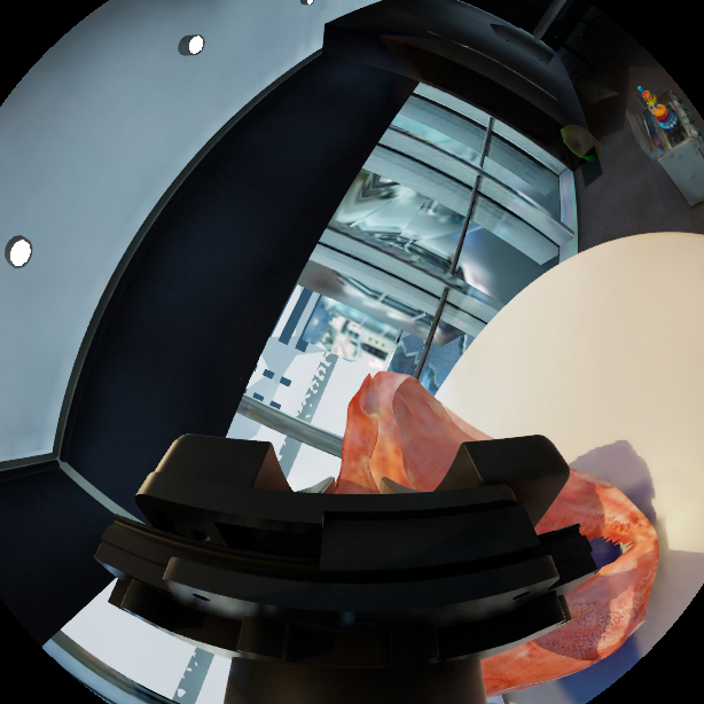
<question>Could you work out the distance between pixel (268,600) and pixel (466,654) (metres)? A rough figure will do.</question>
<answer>0.03 m</answer>
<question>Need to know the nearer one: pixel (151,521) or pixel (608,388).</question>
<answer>pixel (151,521)</answer>
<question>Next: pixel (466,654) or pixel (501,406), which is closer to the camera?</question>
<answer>pixel (466,654)</answer>
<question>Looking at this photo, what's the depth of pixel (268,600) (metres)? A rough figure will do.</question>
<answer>0.02 m</answer>
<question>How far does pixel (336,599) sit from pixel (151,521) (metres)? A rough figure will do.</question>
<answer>0.04 m</answer>
